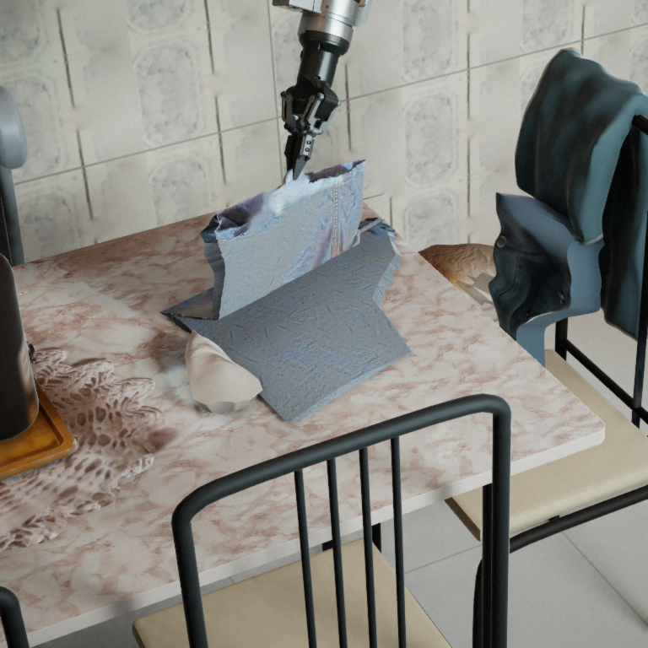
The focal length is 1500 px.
**Question:** How far is the black chair at (359, 596) from where the picture was taken?
**Answer:** 2.20 meters

**Question:** How far is the blue grey garment at (309, 284) from where the picture was taken?
**Answer:** 2.28 meters

**Question:** How far is pixel (213, 352) from where the picture was taken?
**Answer:** 2.10 meters

**Question:** How far is pixel (122, 173) from where the picture was taken?
**Answer:** 3.15 meters

